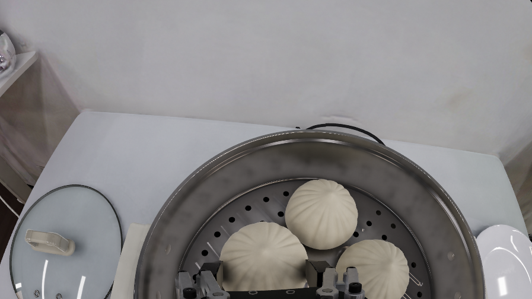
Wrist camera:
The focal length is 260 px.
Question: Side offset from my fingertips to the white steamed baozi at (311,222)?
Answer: 1.8 in right.

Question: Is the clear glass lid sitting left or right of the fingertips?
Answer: Left.

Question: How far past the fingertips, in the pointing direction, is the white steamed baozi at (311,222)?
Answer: 0.5 in.

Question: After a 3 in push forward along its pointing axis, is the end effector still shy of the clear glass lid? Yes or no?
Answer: Yes.

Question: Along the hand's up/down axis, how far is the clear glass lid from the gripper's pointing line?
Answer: 2.5 in down.

